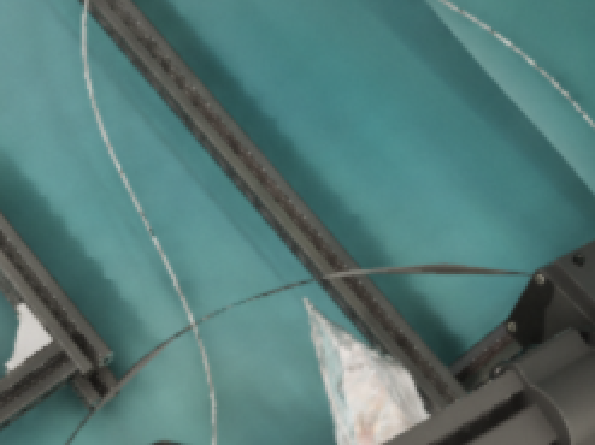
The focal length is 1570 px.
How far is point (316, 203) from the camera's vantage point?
0.968 m

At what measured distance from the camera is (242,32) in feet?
3.286

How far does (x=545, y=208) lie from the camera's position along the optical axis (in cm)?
98.8

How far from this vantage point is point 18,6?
38.78 inches

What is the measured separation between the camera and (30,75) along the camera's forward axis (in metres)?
0.970

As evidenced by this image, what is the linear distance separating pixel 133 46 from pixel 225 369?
0.649 ft

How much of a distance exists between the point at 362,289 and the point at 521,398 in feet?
1.319

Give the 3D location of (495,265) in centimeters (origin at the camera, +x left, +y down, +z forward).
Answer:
(-12.2, 2.7, 96.8)

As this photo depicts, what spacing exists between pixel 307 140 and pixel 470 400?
0.494 metres

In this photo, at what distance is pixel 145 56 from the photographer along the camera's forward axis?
3.097ft

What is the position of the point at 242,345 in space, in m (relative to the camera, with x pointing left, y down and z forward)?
(0.032, 0.071, 0.930)

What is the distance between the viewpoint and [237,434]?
91.0cm

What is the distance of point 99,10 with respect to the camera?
3.120ft

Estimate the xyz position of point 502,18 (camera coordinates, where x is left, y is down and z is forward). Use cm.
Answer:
(-13.1, -13.1, 99.9)

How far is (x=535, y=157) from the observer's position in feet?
3.286
